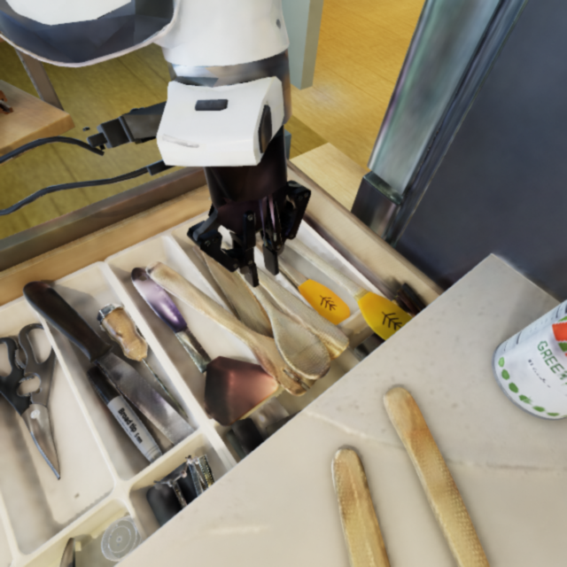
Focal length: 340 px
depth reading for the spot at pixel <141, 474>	336 mm.
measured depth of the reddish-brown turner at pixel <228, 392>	392 mm.
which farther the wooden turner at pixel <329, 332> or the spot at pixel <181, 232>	The spot at pixel <181, 232>.
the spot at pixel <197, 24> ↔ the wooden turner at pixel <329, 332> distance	328 mm.
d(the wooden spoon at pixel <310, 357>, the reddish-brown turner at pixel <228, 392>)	103 mm.
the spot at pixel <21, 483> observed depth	352 mm.
